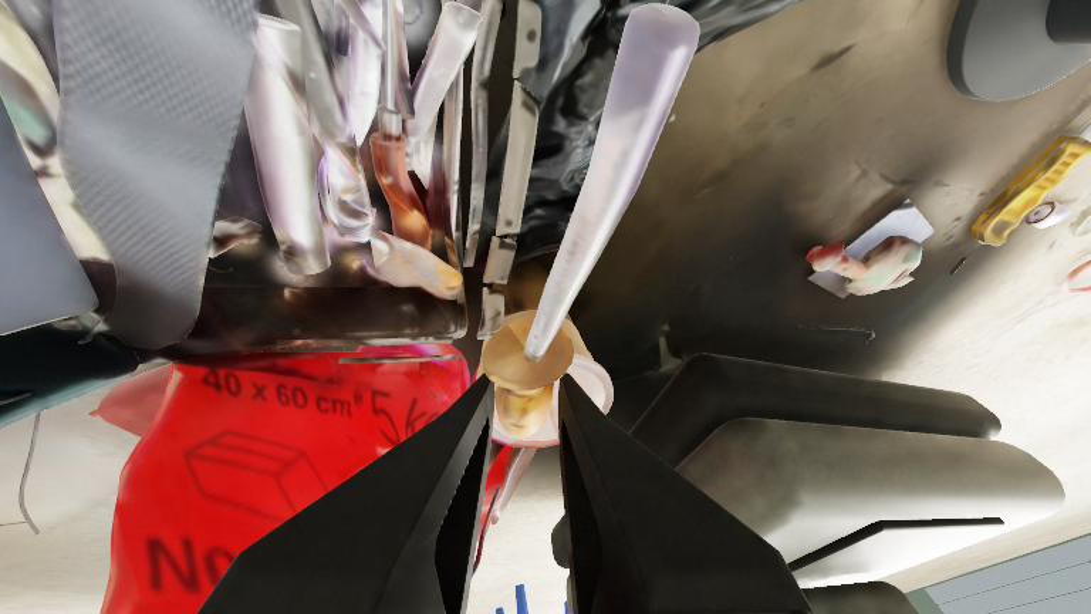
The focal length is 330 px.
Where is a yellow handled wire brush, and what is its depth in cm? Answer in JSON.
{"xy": [1032, 189], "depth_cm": 31.6}
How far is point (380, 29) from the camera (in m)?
0.143
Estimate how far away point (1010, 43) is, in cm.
23.0
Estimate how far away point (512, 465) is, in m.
0.266
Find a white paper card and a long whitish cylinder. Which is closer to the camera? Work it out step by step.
White paper card: pixel (909, 222), depth ≈ 32.8 cm
Long whitish cylinder: pixel (297, 196), depth ≈ 16.3 cm
Depths: 16.3 < 32.8
Answer: long whitish cylinder
